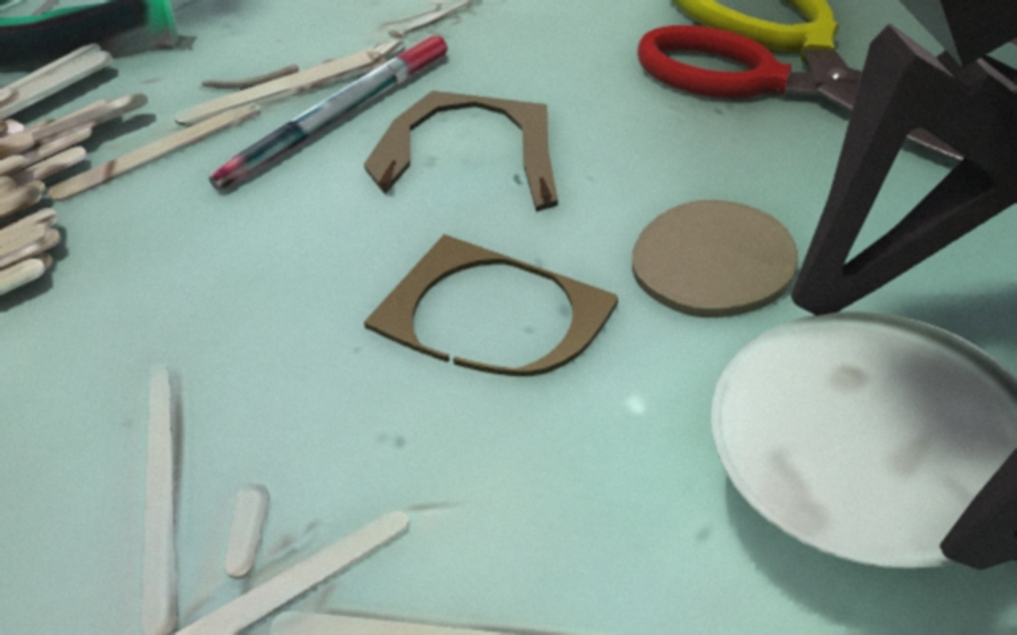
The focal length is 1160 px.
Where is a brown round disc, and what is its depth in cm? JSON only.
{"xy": [669, 269], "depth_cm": 38.9}
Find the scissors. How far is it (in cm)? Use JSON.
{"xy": [730, 43], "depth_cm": 47.7}
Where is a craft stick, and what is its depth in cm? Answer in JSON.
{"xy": [337, 556], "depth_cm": 32.0}
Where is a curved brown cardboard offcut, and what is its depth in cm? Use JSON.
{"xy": [398, 138], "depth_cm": 45.4}
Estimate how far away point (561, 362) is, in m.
0.37
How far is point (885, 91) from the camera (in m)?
0.29
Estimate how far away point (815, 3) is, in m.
0.49
